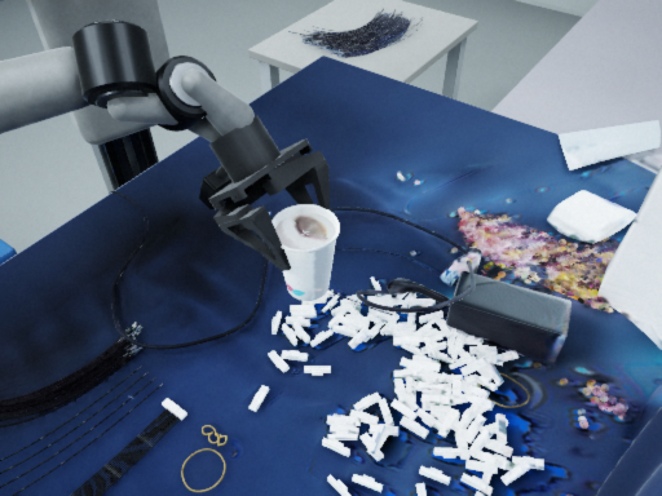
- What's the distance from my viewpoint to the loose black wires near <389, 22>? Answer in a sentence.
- The scene depth at the loose black wires near <389, 22> is 1.511 m.
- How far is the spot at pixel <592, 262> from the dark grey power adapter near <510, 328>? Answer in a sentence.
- The Euclidean distance from the spot at pixel <592, 262> to the dark grey power adapter near <510, 328> measures 0.195 m.
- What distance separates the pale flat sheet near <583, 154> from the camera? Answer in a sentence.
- Seen from the camera, the pale flat sheet near <583, 154> lies at a depth of 0.893 m.
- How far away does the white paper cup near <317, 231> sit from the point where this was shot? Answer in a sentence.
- The depth of the white paper cup near <317, 231> is 0.594 m.
